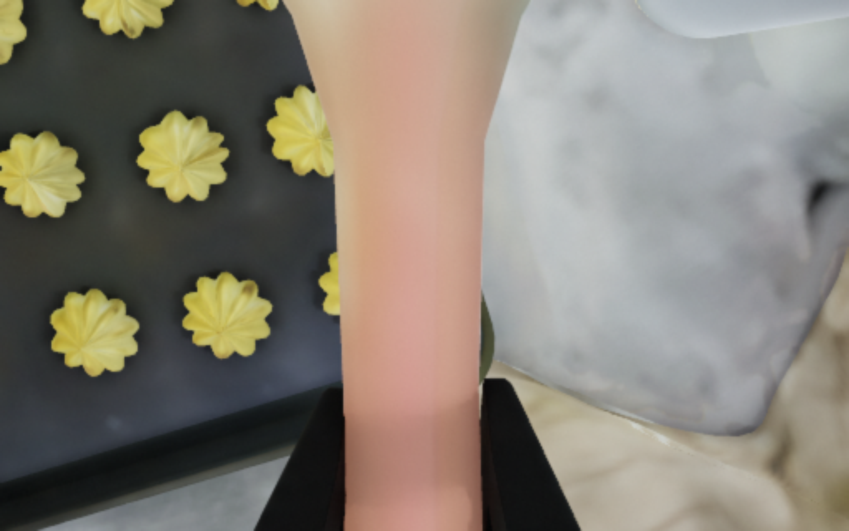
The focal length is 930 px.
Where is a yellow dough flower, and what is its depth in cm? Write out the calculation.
Location: (231, 307)
Edge pixels: (224, 358), (229, 273)
Size in pixels = sqrt((229 - 224)**2 + (358 - 273)**2) = 85 px
Physical size ~ 3.3 cm
Depth = focal length * physical size / size in pixels = 930 * 3.3 / 85 = 36.1 cm
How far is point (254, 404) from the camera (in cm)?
37.9
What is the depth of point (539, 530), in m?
0.089
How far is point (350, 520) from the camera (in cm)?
11.3
